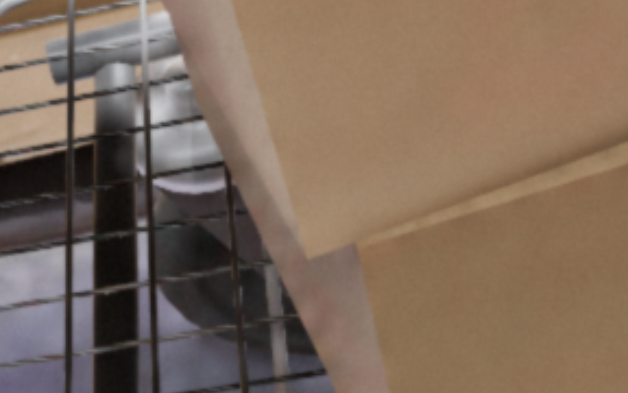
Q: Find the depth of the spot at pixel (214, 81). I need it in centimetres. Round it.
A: I'd say 38 centimetres.
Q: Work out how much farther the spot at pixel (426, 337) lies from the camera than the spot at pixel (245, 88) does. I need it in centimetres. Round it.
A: 7 centimetres, approximately.
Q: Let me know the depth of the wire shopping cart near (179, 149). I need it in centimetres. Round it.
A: Somewhere near 78 centimetres.
